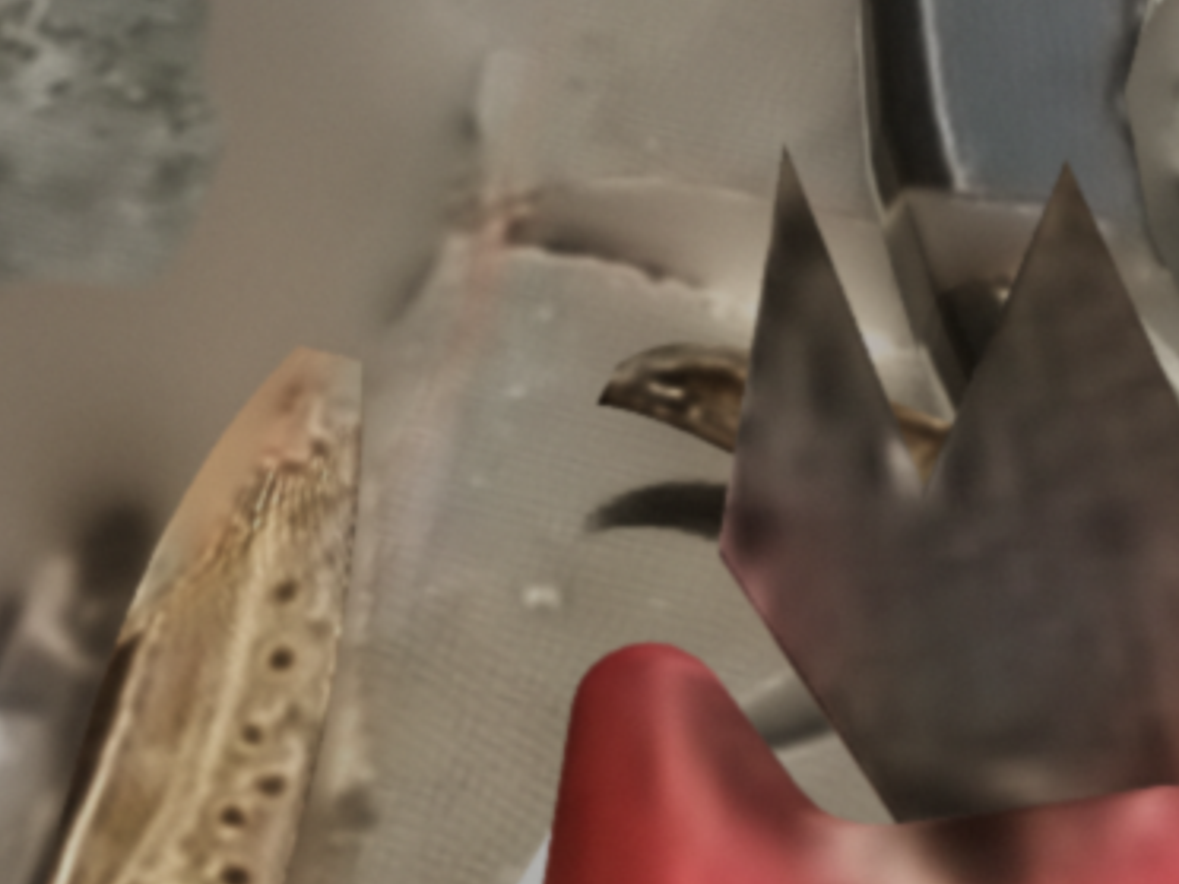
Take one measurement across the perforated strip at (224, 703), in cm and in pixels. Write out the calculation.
Real size ≈ 3.6 cm
Edges: (104, 673), (323, 728)
Apparent size = √((323 − 104)² + (728 − 673)²) = 226 px
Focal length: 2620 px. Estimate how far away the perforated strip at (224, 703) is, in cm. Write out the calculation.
Depth = focal length × real size ÷ apparent size = 2620 × 3.6 ÷ 226 = 41.7 cm
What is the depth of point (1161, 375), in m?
0.117
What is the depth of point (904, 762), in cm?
10.5
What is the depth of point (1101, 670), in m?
0.108
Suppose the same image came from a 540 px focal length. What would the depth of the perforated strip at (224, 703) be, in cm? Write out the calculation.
Depth = focal length × real size ÷ apparent size = 540 × 3.6 ÷ 226 = 8.6 cm
